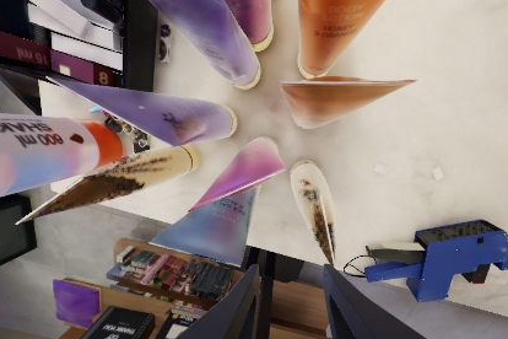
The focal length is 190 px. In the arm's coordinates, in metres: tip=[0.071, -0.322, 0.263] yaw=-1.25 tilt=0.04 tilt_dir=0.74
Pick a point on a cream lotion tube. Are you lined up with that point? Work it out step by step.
Cream lotion tube: at (313, 208)
Where the gripper would land: (287, 172)
Offset right in the image ≈ 0.019 m
Offset up in the image ≈ 0.015 m, ignoring height (the point only appears below the landing spot because of the viewpoint)
Image right, in the arm's axes = (cos(yaw), sin(yaw)) = (cos(-1.25), sin(-1.25)) = (0.315, -0.949)
Image up, in the arm's axes = (-sin(yaw), cos(yaw)) = (0.949, 0.315)
Move = offset right * image right + offset up * image up = 0.019 * (0.315, -0.949) + 0.015 * (0.949, 0.315) = (0.020, -0.013) m
Goal = tip + move = (0.071, -0.322) + (0.020, -0.013) = (0.091, -0.335) m
Length of the move = sqrt(0.020^2 + (-0.013)^2) = 0.024 m
Lined up (within 0.02 m)? 0.024 >= 0.02, so no
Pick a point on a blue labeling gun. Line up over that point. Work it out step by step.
Blue labeling gun: at (474, 251)
Where the gripper would land: (287, 172)
Offset right in the image ≈ 0.294 m
Offset up in the image ≈ -0.123 m
Image right, in the arm's axes = (cos(yaw), sin(yaw)) = (cos(-1.25), sin(-1.25)) = (0.315, -0.949)
Image up, in the arm's axes = (-sin(yaw), cos(yaw)) = (0.949, 0.315)
Move = offset right * image right + offset up * image up = 0.294 * (0.315, -0.949) + (-0.123) * (0.949, 0.315) = (-0.024, -0.318) m
Goal = tip + move = (0.071, -0.322) + (-0.024, -0.318) = (0.047, -0.640) m
Length of the move = sqrt((-0.024)^2 + (-0.318)^2) = 0.319 m
Lined up before moving (within 0.02 m)? 0.319 >= 0.02, so no
